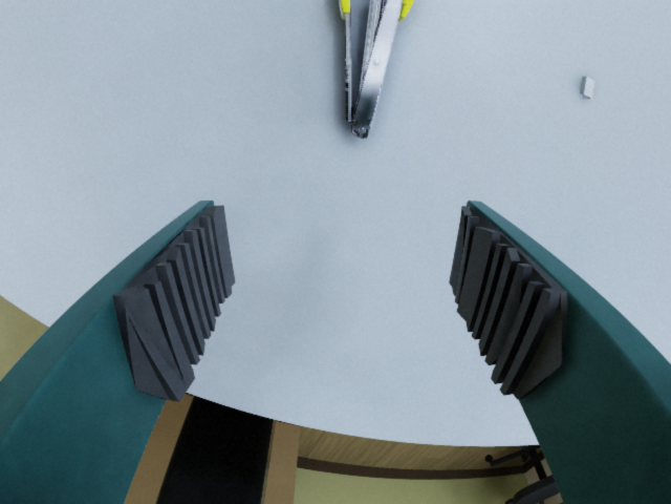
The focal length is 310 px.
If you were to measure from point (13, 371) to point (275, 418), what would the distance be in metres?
0.31

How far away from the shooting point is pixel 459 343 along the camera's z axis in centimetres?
24.0

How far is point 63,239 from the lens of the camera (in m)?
0.20

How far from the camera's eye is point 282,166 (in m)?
0.18

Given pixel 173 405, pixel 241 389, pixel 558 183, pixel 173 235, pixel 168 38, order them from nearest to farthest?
pixel 173 235
pixel 168 38
pixel 558 183
pixel 241 389
pixel 173 405

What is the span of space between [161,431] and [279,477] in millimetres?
565

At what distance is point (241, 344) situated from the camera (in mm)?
240

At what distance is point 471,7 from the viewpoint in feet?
0.43

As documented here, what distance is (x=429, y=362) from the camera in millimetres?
249

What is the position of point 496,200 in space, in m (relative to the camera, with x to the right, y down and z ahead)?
(0.105, -0.034, 0.185)

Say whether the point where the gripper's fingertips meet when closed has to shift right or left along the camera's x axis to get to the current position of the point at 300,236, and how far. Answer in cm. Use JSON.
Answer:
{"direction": "left", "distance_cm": 2.4}

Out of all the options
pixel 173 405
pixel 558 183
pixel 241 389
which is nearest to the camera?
pixel 558 183

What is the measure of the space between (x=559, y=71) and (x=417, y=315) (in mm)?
201

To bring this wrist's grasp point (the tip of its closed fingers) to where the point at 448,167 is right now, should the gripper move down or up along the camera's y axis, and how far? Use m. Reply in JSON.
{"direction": "up", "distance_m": 0.049}

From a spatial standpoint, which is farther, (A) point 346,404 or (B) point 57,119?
(A) point 346,404

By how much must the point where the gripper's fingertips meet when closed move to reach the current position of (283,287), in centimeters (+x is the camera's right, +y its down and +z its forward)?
(-3.7, 2.6, 13.4)

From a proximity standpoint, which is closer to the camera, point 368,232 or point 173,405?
point 368,232

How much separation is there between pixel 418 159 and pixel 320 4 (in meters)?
0.11

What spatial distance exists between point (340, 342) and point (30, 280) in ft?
1.06

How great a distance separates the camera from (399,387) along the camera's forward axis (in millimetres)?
264

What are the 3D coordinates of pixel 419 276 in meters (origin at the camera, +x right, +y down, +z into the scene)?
(0.058, 0.017, 0.211)

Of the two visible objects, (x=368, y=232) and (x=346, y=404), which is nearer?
(x=368, y=232)

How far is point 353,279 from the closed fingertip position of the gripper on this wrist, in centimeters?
13.3

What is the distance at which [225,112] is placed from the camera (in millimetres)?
162

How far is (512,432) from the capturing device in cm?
31.9

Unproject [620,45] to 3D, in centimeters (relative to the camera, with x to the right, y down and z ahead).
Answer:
(20.9, -15.1, 12.6)
